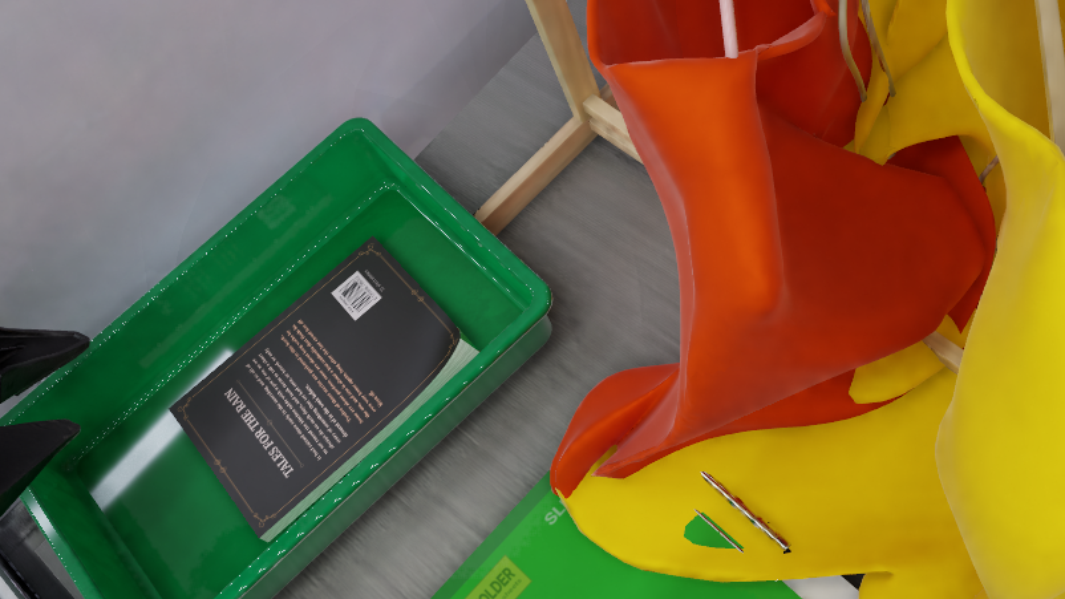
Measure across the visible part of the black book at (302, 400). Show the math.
True size ~ 21.0 cm
Edge pixels: (216, 477), (426, 292)
Apparent size = sqrt((426 - 216)**2 + (477 - 292)**2) = 280 px
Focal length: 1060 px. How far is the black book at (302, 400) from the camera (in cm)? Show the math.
Depth = focal length * true size / apparent size = 1060 * 21.0 / 280 = 79.5 cm
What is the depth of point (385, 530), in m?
0.773
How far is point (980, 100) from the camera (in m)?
0.337
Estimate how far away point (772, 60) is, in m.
0.563
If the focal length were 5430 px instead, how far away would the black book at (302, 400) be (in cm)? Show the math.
Depth = focal length * true size / apparent size = 5430 * 21.0 / 280 = 407.2 cm
